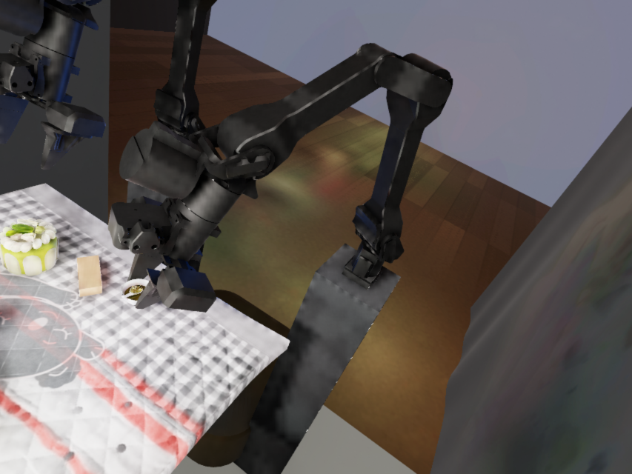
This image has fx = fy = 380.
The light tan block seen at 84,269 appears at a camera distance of 53.8 cm.
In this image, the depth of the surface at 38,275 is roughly 52.5 cm.
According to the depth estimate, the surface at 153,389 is 45.1 cm from the camera.
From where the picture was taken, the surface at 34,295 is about 49.9 cm away.
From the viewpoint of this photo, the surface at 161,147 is 38.1 cm away.
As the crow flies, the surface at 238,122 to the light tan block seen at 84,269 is 31.4 cm.
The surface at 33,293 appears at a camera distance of 50.0 cm.
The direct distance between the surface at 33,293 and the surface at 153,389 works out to 21.2 cm.
